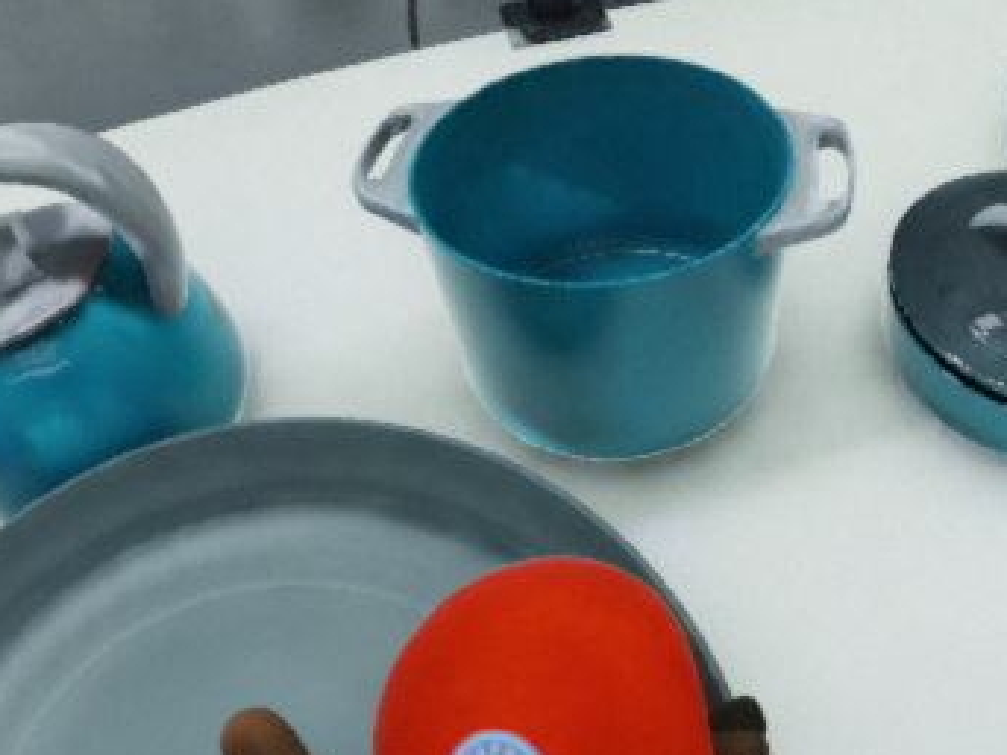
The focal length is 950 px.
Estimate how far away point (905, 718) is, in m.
0.22
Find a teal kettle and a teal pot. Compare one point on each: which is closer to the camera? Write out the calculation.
Teal kettle: at (74, 395), depth ≈ 27.1 cm
Teal pot: at (565, 312), depth ≈ 24.0 cm
Compare the depths: 24.0 < 27.1
Closer to the camera: teal pot
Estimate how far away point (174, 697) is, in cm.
24.7
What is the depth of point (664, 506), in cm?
27.8
